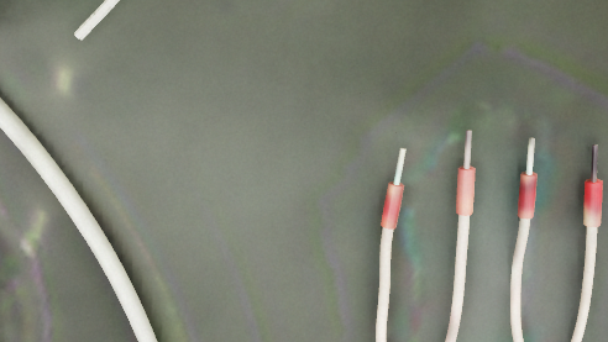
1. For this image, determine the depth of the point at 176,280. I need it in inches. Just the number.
7.1
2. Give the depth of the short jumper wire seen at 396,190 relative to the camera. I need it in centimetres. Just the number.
16.5
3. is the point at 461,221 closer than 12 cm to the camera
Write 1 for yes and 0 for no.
0
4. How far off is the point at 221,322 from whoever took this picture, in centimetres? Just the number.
18.5
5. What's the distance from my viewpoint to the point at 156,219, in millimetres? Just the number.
175
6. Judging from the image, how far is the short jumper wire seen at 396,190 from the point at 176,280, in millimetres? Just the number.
58
